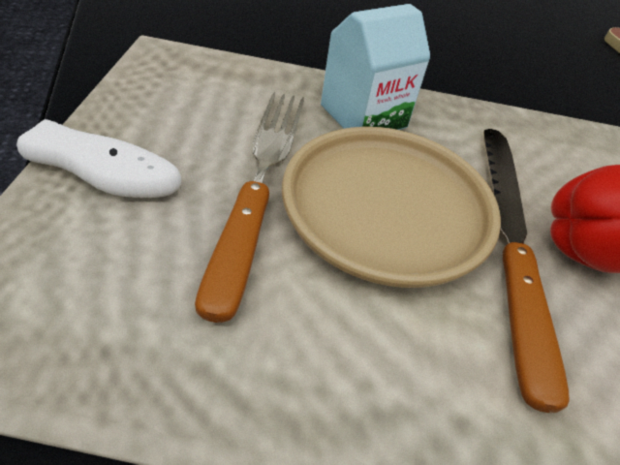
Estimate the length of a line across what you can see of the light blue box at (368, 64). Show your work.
Actual span ≈ 6.4 cm
Edges: (327, 59), (425, 73)
Apparent span = sqrt((425 - 327)^2 + (73 - 59)^2) = 99 px
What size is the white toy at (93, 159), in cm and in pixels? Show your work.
Actual span ≈ 9.3 cm
Edges: (21, 135), (178, 187)
Apparent span = sqrt((178 - 21)^2 + (187 - 135)^2) = 165 px
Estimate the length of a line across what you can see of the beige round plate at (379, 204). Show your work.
Actual span ≈ 12.2 cm
Edges: (284, 172), (496, 242)
Apparent span = sqrt((496 - 284)^2 + (242 - 172)^2) = 223 px
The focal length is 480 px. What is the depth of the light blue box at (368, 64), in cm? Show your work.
Distance = focal length * actual span / apparent span = 480 * 6.4 / 99 = 31.0 cm
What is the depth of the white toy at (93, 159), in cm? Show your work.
Distance = focal length * actual span / apparent span = 480 * 9.3 / 165 = 27.1 cm
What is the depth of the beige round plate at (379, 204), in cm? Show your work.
Distance = focal length * actual span / apparent span = 480 * 12.2 / 223 = 26.3 cm
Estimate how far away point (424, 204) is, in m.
0.281
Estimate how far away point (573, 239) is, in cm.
24.7
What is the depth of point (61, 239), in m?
0.241
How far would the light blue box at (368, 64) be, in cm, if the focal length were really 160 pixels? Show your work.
Distance = focal length * actual span / apparent span = 160 * 6.4 / 99 = 10.3 cm
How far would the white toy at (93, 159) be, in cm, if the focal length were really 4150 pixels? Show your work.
Distance = focal length * actual span / apparent span = 4150 * 9.3 / 165 = 233.9 cm
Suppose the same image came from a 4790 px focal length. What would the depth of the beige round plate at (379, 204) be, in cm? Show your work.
Distance = focal length * actual span / apparent span = 4790 * 12.2 / 223 = 262.1 cm
